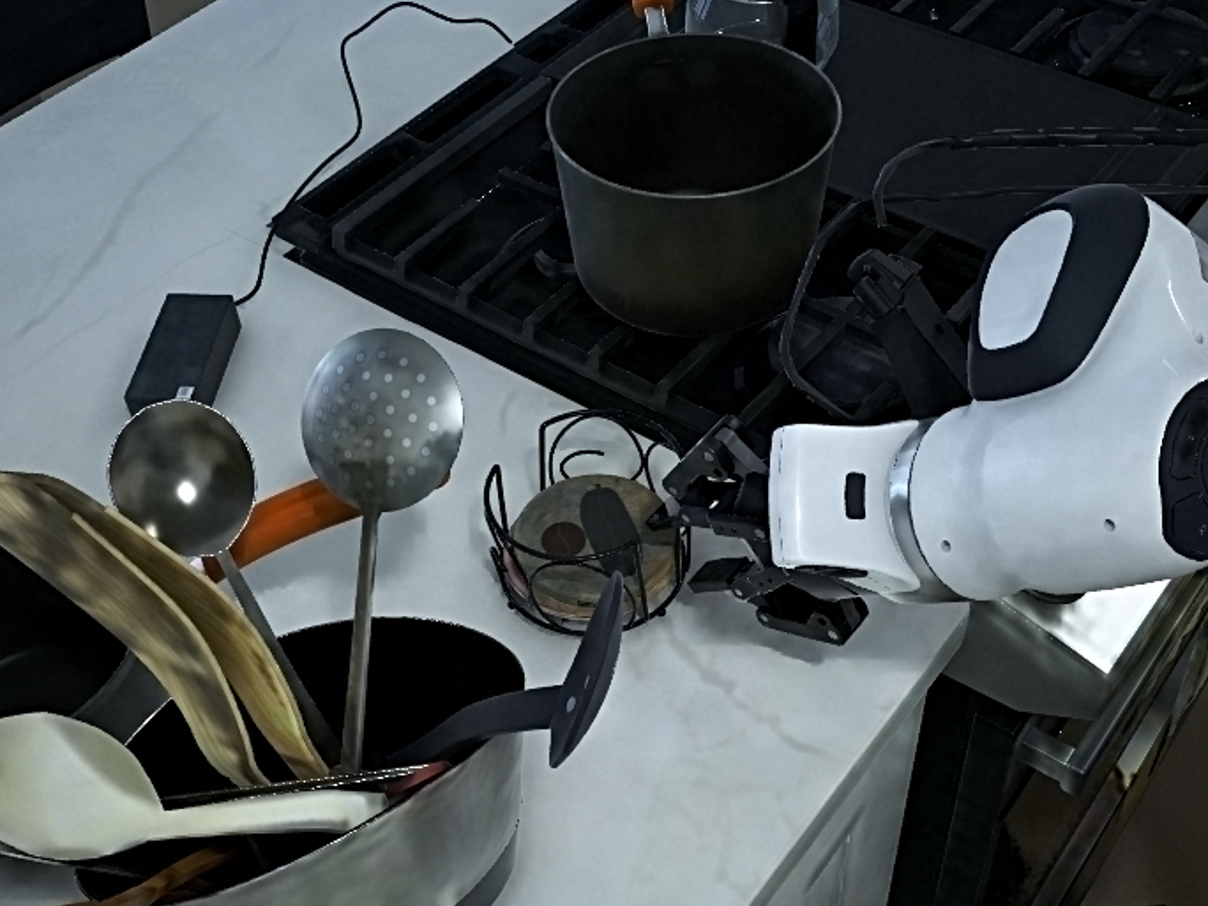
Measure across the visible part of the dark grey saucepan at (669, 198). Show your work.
Physical span ~ 21.6 cm
Opposite edges: (615, 317), (745, 37)
Span in the image = sqrt((745 - 615)**2 + (317 - 37)**2) = 309 px
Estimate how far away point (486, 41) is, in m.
1.369
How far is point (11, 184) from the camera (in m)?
1.256
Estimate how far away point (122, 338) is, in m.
1.119
